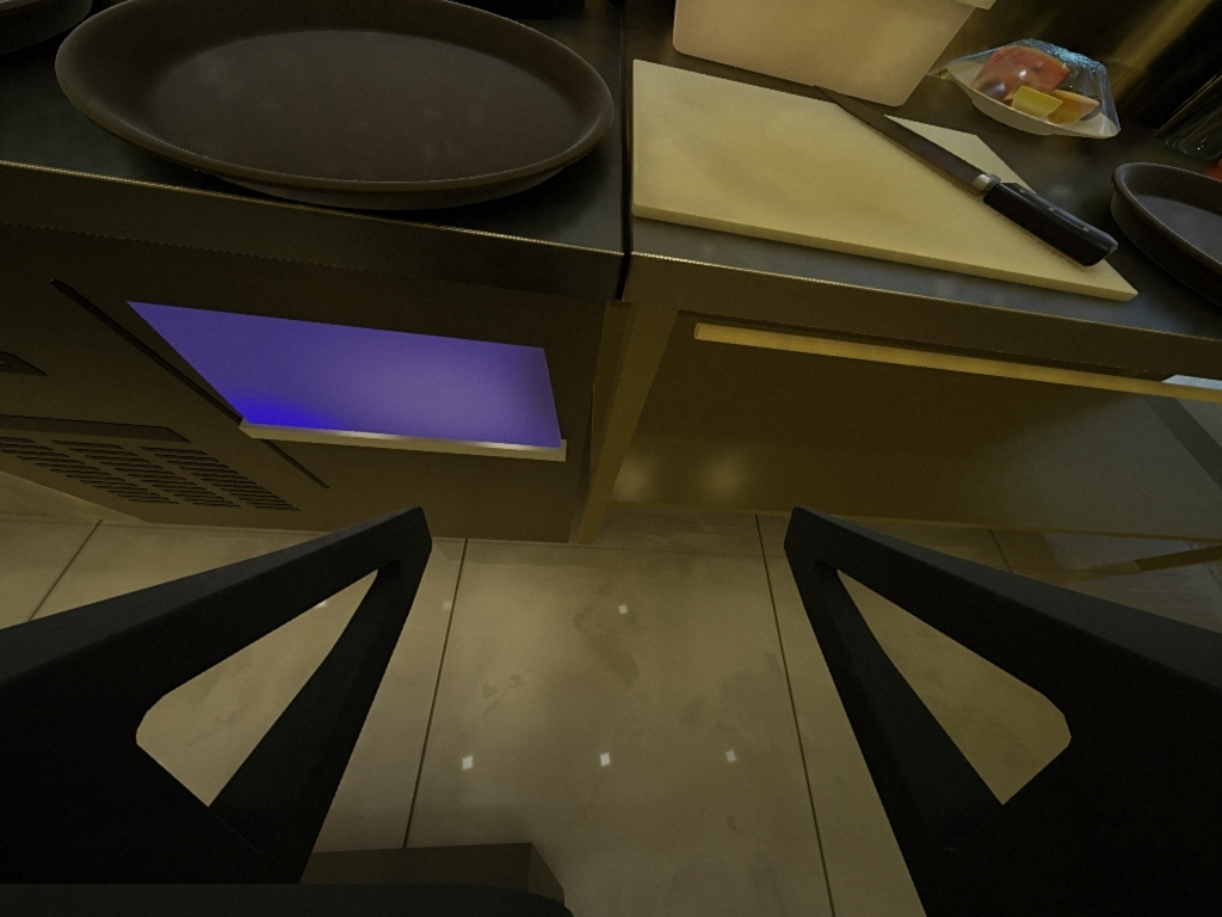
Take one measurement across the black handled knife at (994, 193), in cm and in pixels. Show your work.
Actual size ≈ 30.1 cm
Opposite edges: (841, 108), (1107, 256)
Apparent size = √((1107 - 841)² + (256 - 108)²) = 304 px
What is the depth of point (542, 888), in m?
0.560
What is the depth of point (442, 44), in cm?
35.6
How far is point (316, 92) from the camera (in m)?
0.277
